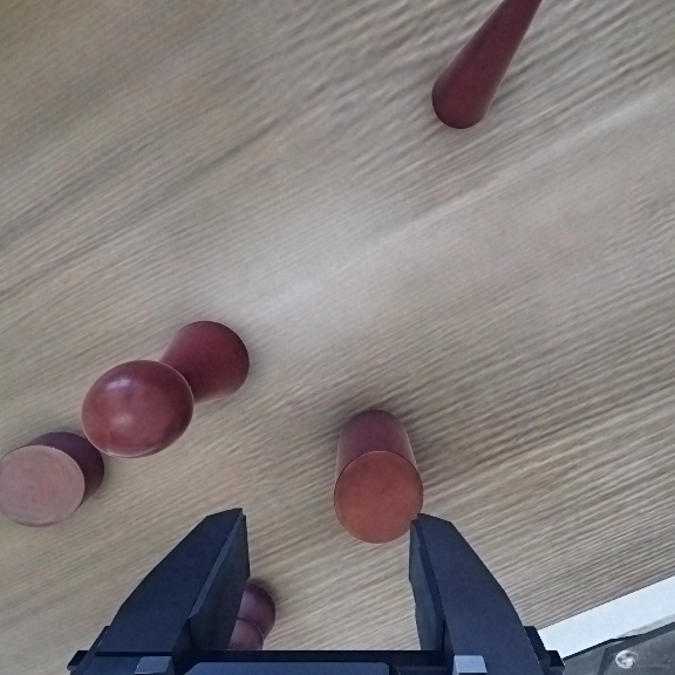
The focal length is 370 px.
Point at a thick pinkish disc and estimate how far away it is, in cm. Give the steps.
Position in the image: (55, 475)
Edges: (26, 442), (68, 517)
Size in pixels = √((68 - 26)² + (517 - 442)²) = 86 px
True size ≈ 4.1 cm
Depth = focal length × true size / size in pixels = 370 × 4.1 / 86 = 17.6 cm
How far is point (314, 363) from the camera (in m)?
0.175
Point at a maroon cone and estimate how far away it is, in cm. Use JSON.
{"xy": [488, 58], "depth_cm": 11.3}
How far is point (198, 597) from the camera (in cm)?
8.1
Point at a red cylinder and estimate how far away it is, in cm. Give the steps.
Position in the image: (369, 462)
Edges: (379, 409), (379, 543)
Size in pixels = 543 - 409 = 134 px
True size ≈ 5.6 cm
Depth = focal length × true size / size in pixels = 370 × 5.6 / 134 = 15.5 cm
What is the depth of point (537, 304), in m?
0.170
